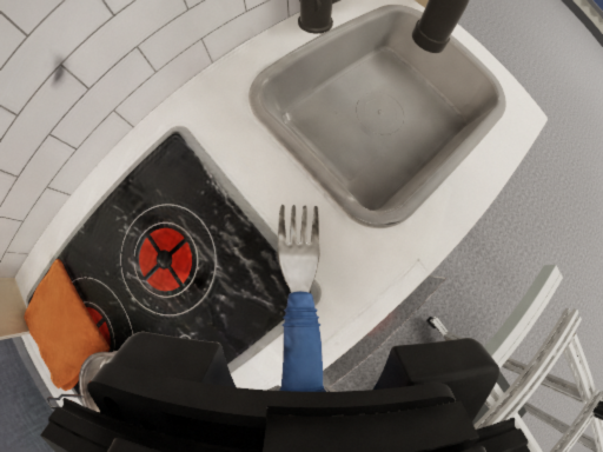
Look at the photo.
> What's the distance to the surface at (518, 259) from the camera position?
83.5 centimeters.
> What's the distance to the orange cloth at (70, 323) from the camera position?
19.1 centimeters.
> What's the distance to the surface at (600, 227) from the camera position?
84.4 centimeters.
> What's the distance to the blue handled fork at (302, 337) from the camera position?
13.8 centimeters.
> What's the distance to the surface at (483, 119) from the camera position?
22.2 centimeters.
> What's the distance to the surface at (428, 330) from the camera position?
81.0 centimeters.
